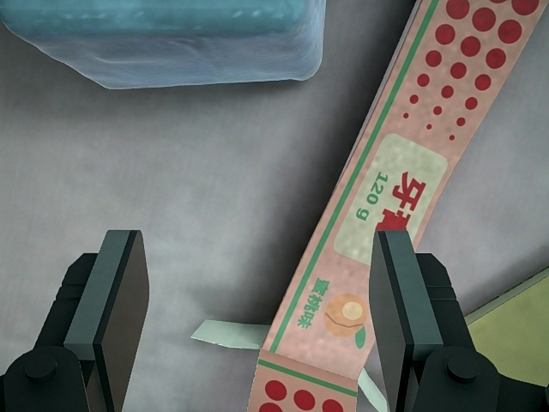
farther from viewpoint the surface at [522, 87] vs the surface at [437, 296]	The surface at [522, 87]
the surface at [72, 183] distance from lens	299 millimeters
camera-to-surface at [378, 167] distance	261 millimeters
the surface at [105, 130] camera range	296 millimeters
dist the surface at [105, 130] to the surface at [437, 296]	204 millimeters
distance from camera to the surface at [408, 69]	255 millimeters
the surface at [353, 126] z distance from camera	294 millimeters
